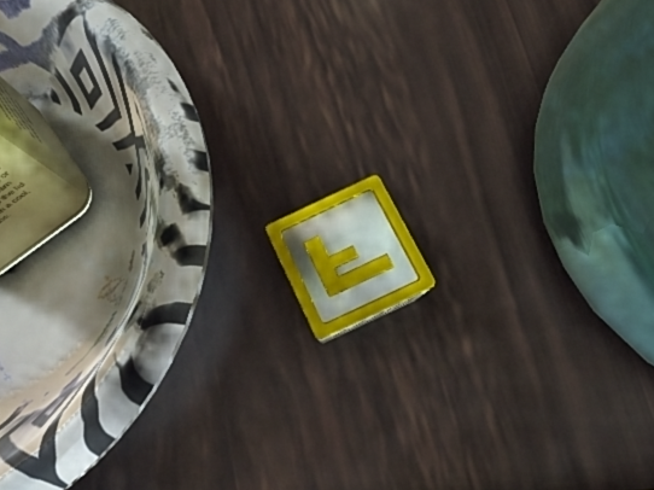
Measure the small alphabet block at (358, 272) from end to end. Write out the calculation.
True size ~ 3.0 cm
Edges: (323, 198), (379, 317)
Apparent size = sqrt((379 - 323)**2 + (317 - 198)**2) = 132 px
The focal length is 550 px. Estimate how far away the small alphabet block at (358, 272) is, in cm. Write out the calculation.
Depth = focal length * true size / apparent size = 550 * 3.0 / 132 = 12.5 cm
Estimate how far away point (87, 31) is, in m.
0.14
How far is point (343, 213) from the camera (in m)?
0.13
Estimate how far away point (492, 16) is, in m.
0.17
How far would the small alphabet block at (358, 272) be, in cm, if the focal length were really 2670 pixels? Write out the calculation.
Depth = focal length * true size / apparent size = 2670 * 3.0 / 132 = 60.7 cm
